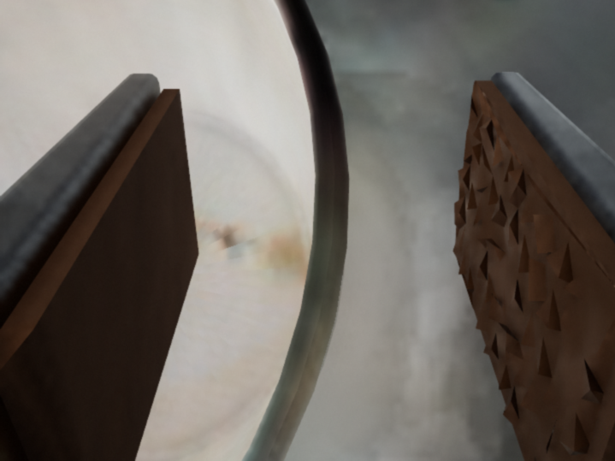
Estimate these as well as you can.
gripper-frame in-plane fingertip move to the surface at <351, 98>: 0.8 cm to the right, then 2.0 cm down
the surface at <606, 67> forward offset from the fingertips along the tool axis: 7.6 cm
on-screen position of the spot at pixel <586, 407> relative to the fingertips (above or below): below
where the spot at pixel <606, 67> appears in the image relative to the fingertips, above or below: above
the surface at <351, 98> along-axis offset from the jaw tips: 8.8 cm
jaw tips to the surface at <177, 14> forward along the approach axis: 7.5 cm
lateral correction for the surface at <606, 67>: right
